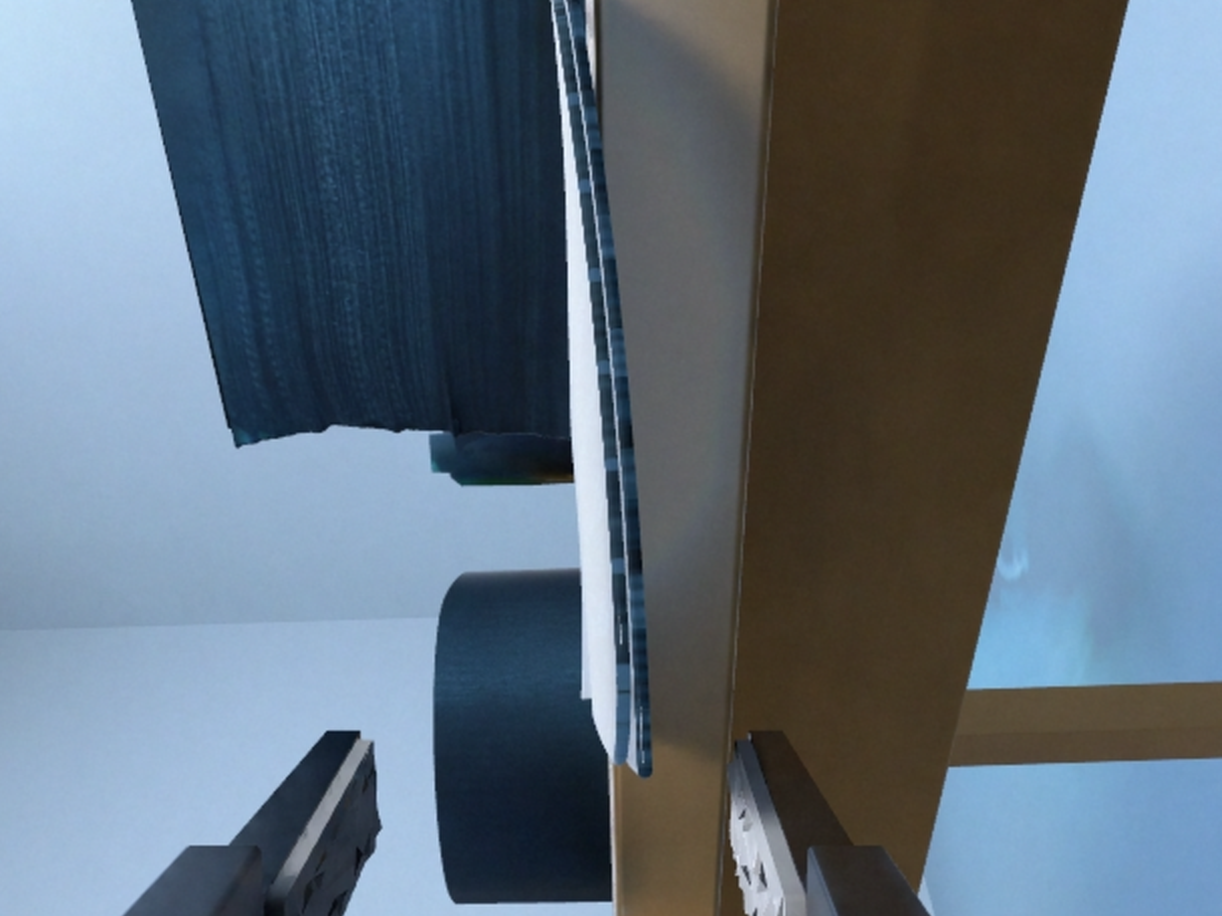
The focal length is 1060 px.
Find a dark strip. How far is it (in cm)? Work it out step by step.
Pixel: (619, 558)
Opposite edges: (587, 44), (619, 764)
Size in pixels = √((619 - 587)² + (764 - 44)²) = 721 px
Real size ≈ 8.0 cm
Distance = focal length · real size / size in pixels = 1060 · 8.0 / 721 = 11.8 cm
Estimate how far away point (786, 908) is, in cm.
9.9
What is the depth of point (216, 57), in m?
0.446
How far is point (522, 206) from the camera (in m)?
0.481
